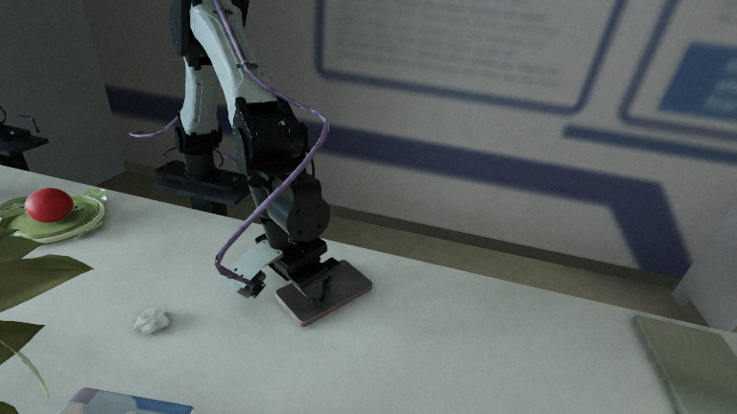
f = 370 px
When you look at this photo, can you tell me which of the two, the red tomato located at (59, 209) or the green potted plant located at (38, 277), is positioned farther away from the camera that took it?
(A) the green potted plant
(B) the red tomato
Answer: B
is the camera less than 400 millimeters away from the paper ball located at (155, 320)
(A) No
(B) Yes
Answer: A
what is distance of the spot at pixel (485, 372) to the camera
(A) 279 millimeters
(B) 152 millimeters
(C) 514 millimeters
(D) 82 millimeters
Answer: C
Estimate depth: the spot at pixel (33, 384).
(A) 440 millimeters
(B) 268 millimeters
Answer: A
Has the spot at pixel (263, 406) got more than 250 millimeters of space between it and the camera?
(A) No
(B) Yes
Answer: B
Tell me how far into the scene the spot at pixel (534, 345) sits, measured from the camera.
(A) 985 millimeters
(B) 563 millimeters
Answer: B
